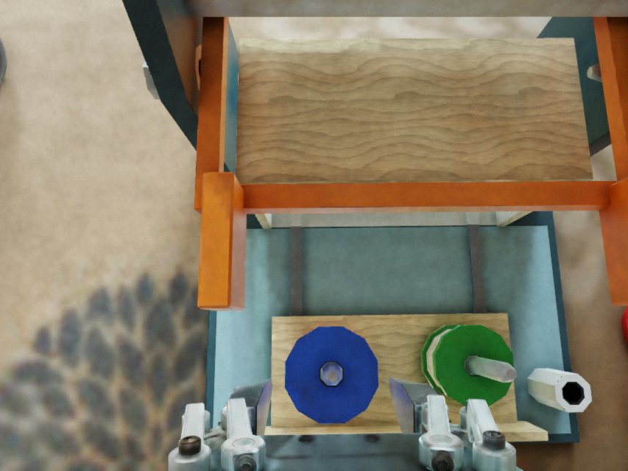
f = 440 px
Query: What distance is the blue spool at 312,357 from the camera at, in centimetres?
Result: Estimated at 22.1 cm.
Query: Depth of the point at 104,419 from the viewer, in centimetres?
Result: That's 30.6 cm.
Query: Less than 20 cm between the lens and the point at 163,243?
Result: no
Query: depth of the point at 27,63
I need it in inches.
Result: It's roughly 14.2 in from the lens.
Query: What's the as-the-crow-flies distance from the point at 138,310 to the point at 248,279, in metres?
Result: Around 0.082 m, point to point.
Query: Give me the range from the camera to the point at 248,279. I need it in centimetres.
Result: I'd say 31.5 cm.
